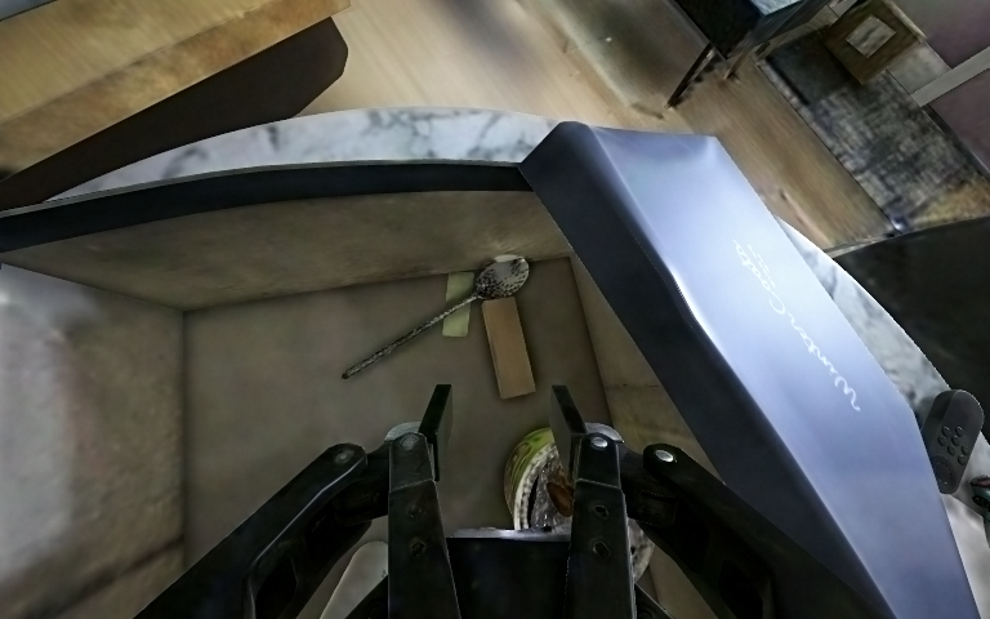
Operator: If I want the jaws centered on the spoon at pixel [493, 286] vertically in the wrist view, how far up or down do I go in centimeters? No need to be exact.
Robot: up 3 cm
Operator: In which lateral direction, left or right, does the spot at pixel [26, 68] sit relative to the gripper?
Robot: left
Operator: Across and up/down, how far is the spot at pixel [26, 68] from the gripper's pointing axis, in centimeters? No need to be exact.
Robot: left 30 cm / up 18 cm
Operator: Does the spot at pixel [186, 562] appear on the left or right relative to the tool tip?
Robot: left
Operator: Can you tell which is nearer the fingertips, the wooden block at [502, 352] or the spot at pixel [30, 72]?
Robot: the wooden block at [502, 352]
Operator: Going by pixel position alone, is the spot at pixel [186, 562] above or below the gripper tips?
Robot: below
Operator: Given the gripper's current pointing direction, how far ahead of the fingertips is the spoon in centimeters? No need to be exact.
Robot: 12 cm
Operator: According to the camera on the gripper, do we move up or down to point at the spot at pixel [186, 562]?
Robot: down
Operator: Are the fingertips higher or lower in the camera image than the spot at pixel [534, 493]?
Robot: higher
